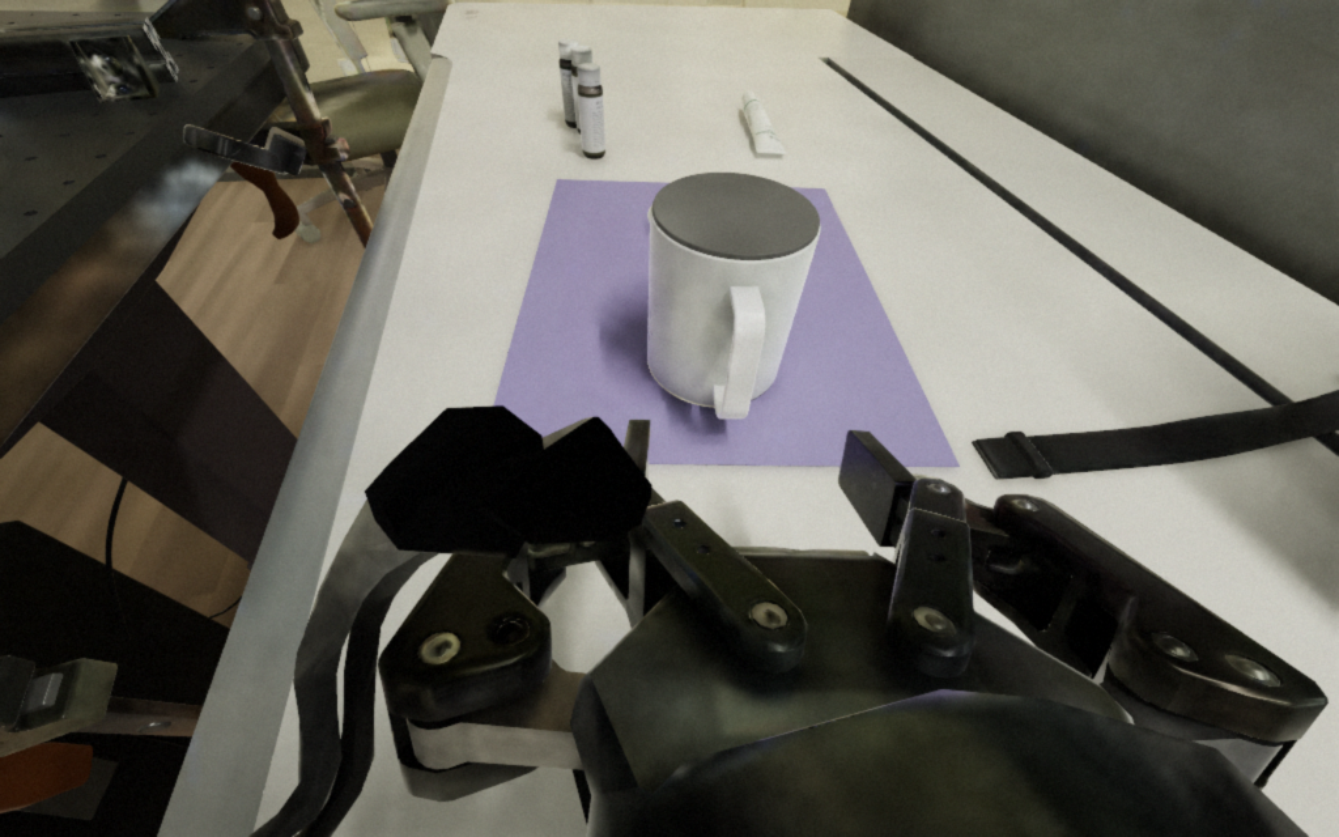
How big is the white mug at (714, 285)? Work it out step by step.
Actual size ≈ 12.5 cm
Opposite edges: (680, 398), (749, 175)
Apparent size = sqrt((749 - 680)^2 + (398 - 175)^2) = 233 px
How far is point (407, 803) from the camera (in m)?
0.17
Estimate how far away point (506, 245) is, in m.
0.39
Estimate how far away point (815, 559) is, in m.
0.10
